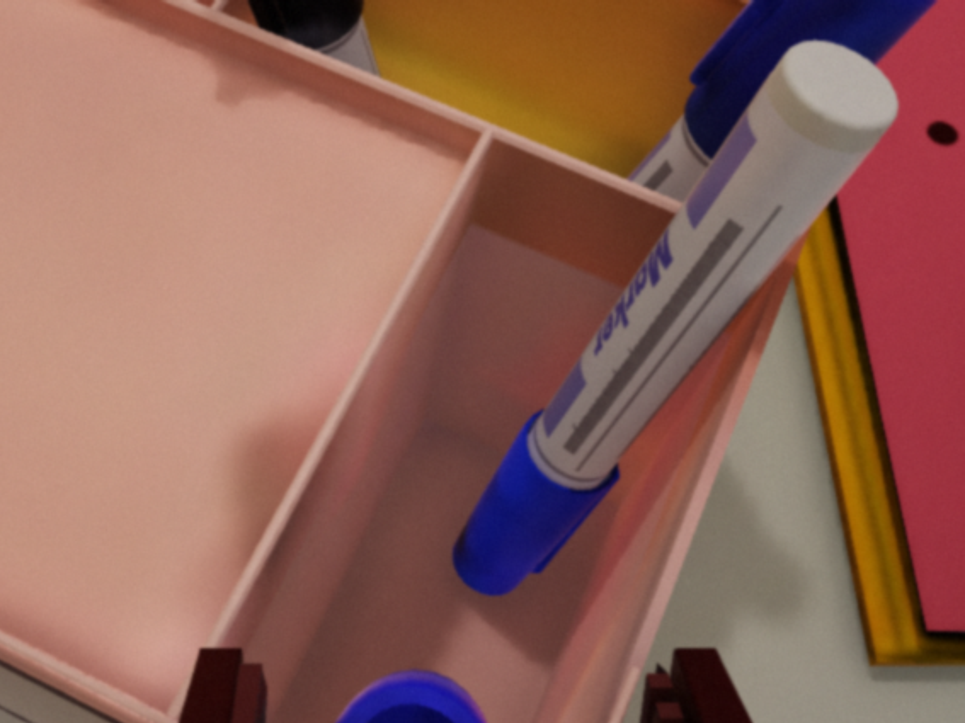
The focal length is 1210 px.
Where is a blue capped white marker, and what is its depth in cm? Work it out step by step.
Location: (753, 220)
Edge pixels: (662, 234), (748, 299)
Apparent span = √((748 − 662)² + (299 − 234)²) = 108 px
Real span ≈ 1.4 cm
Distance = focal length × real span / apparent span = 1210 × 1.4 / 108 = 15.7 cm
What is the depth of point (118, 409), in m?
0.161
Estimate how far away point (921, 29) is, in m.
0.293
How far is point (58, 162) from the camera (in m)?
0.177
